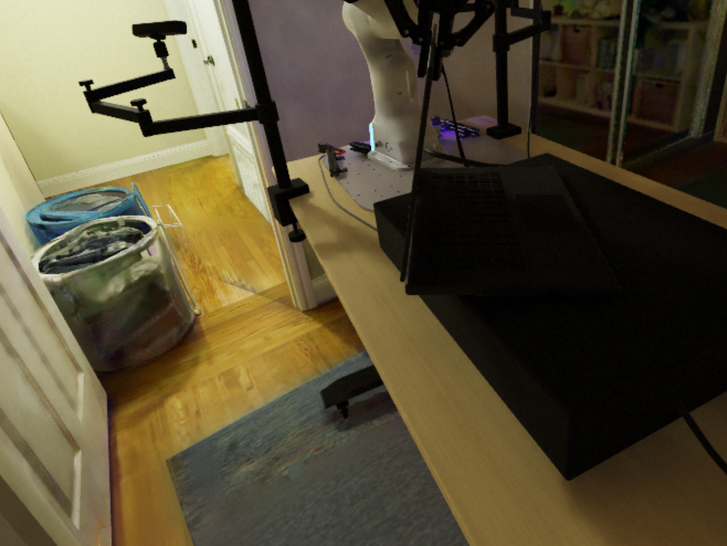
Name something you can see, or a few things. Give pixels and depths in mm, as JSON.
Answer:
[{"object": "laptop", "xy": [486, 206], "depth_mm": 650}, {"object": "door", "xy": [48, 459], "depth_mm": 1214}]

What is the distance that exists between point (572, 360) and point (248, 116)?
2.625 feet

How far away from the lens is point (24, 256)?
153.1 cm

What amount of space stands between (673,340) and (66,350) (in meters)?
1.721

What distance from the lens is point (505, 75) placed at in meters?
1.109

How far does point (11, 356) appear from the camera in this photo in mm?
1225

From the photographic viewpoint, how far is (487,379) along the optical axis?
53.8cm

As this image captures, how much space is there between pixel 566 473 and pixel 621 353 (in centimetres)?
11.8

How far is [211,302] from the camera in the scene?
7.618 feet

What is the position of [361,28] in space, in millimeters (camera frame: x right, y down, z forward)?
(-1, -563, 1033)

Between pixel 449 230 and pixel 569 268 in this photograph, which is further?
pixel 449 230

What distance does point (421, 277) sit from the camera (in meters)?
0.525

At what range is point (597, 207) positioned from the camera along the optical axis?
646mm

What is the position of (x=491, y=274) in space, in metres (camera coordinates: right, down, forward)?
(0.144, 0.001, 0.517)

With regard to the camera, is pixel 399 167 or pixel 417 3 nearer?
pixel 417 3

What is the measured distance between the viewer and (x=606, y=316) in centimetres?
46.8

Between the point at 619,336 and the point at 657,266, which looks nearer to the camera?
the point at 619,336

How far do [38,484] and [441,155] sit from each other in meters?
1.089
